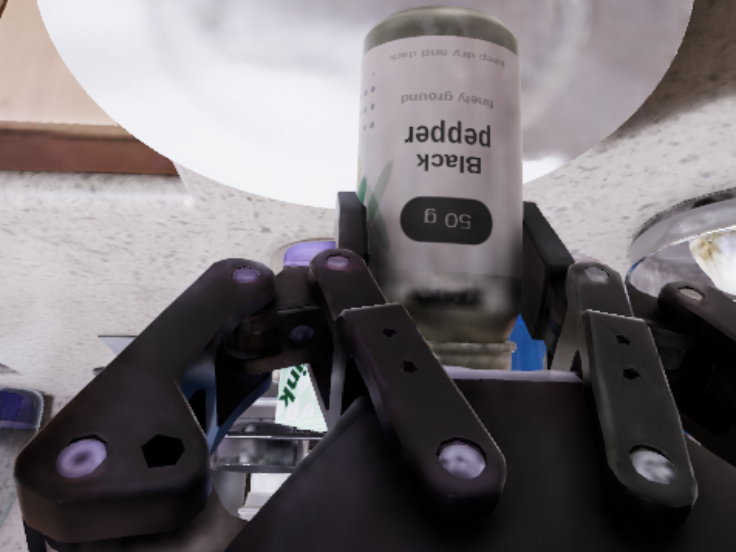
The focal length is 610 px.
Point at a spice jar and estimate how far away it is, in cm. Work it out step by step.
Position in the image: (429, 76)
Endpoints: (439, 4), (439, 341)
Apparent size = 341 - 4 = 337 px
True size ≈ 8.4 cm
Depth = focal length × true size / apparent size = 610 × 8.4 / 337 = 15.2 cm
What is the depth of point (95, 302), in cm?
52.7
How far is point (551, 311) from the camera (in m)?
0.138
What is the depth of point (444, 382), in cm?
9.0
